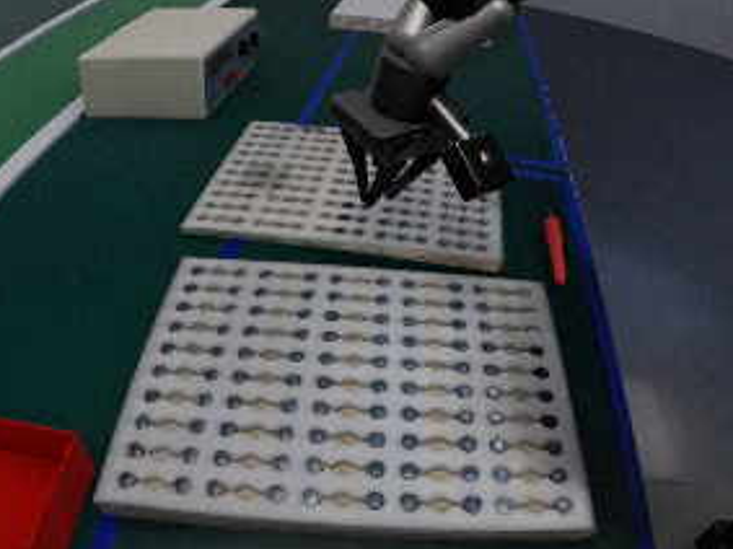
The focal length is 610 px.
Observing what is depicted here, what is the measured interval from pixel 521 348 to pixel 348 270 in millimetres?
157

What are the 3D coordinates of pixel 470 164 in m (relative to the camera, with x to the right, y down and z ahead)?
(0.071, -0.078, 0.421)

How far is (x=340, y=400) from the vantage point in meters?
0.403

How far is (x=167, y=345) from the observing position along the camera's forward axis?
43.5 centimetres

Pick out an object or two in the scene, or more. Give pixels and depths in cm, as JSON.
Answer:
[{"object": "red tray", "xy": [11, 503], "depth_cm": 34.9}, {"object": "beige instrument box", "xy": [133, 60], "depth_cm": 73.7}, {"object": "white rectangular slab", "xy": [247, 501], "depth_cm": 34.0}]

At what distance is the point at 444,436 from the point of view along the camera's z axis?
383mm

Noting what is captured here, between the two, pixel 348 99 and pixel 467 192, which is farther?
pixel 348 99

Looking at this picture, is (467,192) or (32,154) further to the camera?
(32,154)

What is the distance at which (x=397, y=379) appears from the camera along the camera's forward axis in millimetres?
420

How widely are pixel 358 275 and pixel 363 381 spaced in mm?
116

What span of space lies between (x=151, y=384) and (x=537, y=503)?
0.890ft

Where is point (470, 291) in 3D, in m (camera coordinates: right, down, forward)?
(0.085, 0.014, 0.499)

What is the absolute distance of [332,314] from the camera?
1.535ft

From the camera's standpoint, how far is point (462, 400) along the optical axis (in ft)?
1.338

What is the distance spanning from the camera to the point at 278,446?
0.372m

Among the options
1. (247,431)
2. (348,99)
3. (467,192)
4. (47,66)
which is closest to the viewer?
(247,431)

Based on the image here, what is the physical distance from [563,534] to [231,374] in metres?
0.245

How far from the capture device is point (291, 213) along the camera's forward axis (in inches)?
23.86
